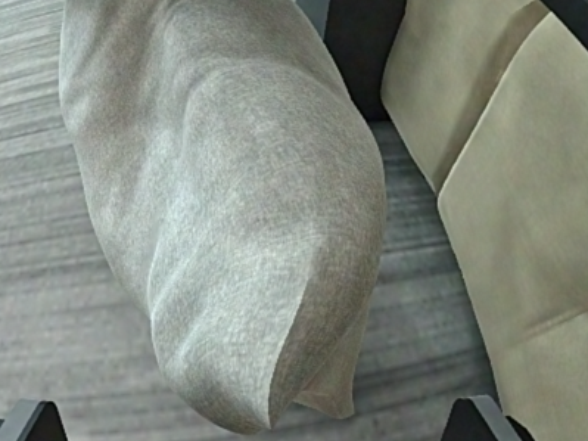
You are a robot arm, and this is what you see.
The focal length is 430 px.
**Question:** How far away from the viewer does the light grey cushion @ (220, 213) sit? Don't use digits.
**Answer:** One hundred twenty-one millimetres

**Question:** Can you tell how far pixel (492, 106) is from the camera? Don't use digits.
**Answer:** Three hundred fifty-seven millimetres

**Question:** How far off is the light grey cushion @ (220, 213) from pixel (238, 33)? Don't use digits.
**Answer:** Ninety-four millimetres

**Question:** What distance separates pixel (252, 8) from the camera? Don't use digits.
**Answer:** One hundred ninety-nine millimetres

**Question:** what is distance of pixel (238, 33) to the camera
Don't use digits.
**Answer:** One hundred seventy-two millimetres

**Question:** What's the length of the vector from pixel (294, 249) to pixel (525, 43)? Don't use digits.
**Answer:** Three hundred twenty-two millimetres

